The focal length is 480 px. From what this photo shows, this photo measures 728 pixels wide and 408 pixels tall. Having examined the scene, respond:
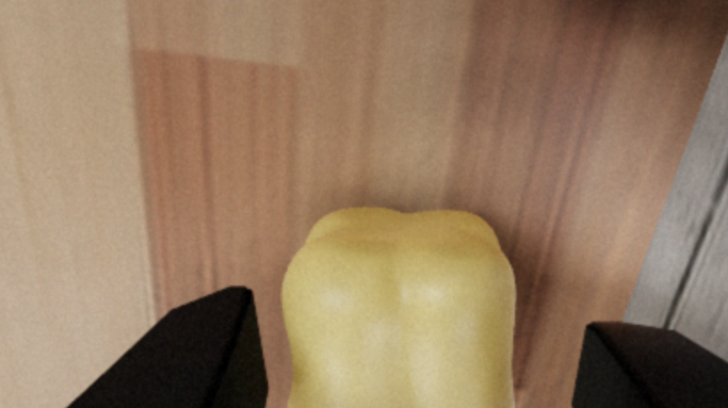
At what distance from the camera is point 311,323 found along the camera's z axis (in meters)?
0.069

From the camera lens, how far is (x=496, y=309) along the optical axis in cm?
6.8

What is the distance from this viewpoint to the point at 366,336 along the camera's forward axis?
0.221 ft

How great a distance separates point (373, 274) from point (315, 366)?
0.017 meters

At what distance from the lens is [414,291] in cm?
6.8

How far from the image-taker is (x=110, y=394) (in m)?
0.059

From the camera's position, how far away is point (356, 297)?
67 millimetres

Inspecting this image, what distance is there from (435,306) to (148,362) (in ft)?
0.125

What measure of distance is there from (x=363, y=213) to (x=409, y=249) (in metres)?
0.020

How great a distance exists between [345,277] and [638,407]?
4.0 cm

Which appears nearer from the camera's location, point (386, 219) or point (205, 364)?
point (205, 364)

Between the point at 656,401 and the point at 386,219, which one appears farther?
the point at 386,219

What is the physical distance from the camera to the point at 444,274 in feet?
0.219

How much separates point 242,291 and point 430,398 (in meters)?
0.033

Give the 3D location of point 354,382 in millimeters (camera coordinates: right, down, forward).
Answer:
(-1, 26, 69)

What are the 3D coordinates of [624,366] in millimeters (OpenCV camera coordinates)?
(34, 21, 58)

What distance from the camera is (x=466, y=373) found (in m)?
0.069

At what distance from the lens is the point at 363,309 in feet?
0.220

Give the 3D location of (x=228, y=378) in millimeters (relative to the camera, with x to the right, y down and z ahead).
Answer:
(-17, 23, 63)
